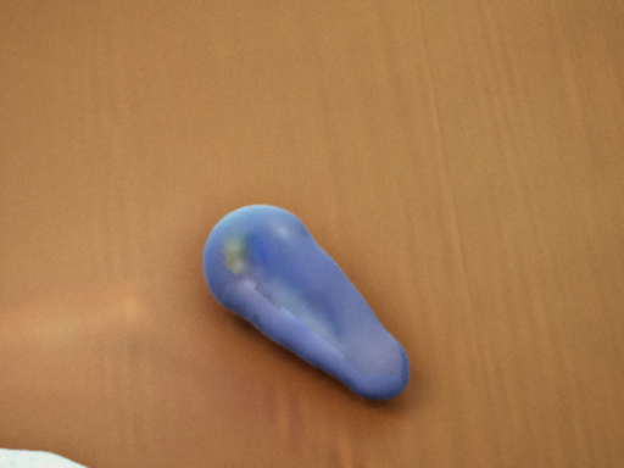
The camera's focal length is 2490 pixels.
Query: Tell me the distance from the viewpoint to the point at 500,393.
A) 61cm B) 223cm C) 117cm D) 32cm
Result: A
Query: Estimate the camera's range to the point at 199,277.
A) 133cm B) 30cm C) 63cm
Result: C
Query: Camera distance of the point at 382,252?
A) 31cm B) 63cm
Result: B
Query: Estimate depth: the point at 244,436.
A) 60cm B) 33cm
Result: A
